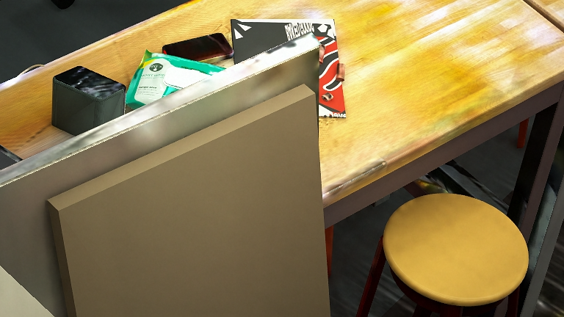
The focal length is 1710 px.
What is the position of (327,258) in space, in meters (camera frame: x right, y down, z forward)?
(0.116, 0.254, 4.351)

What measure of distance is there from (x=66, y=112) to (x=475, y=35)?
0.925 metres

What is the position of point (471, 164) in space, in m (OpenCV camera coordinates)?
(0.528, 0.017, 4.764)

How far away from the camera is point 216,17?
142.55 inches

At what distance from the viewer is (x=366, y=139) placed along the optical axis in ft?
11.175

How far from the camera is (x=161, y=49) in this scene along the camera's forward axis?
3533 millimetres

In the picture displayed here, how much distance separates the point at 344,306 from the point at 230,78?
5.036 feet

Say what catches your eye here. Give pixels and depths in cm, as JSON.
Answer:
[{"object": "stool", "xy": [465, 267], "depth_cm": 360.5}]

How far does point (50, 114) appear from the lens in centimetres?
336.5

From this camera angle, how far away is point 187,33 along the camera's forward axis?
357.7cm

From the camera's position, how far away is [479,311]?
3609mm

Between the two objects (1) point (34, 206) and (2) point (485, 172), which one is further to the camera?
(2) point (485, 172)

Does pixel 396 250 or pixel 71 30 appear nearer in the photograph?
pixel 396 250

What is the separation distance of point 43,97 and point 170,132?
0.599 meters

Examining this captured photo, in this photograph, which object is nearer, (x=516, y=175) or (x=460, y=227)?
(x=460, y=227)

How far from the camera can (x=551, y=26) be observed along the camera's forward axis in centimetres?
371.4

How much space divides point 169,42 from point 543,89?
0.794 metres

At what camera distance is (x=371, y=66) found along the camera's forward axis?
356.3cm
